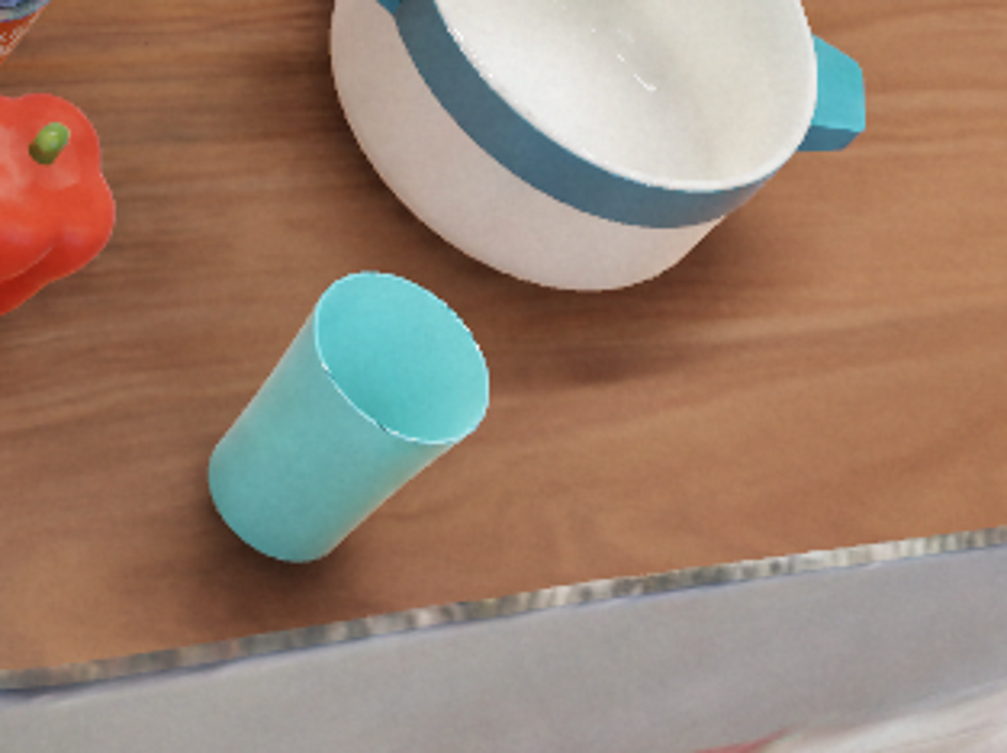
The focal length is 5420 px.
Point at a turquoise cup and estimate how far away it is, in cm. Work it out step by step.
Position in the image: (294, 474)
Endpoints: (231, 527), (450, 309)
Size in pixels = sqrt((450 - 231)^2 + (527 - 309)^2) = 309 px
Physical size ≈ 7.7 cm
Depth = focal length * physical size / size in pixels = 5420 * 7.7 / 309 = 135.1 cm
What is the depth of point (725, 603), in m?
1.21
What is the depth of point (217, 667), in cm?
109.9
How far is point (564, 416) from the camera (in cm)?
143.0
